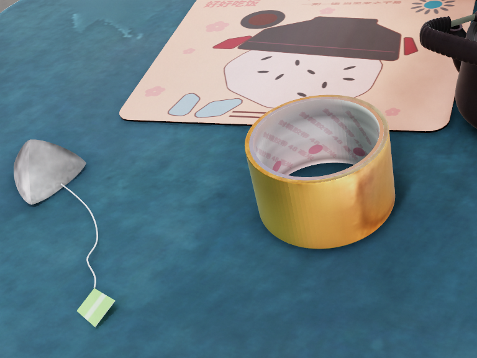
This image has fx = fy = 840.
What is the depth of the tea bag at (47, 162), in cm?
61.3
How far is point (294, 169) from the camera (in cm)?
57.7
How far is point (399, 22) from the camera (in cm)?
70.6
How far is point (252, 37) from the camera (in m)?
0.732
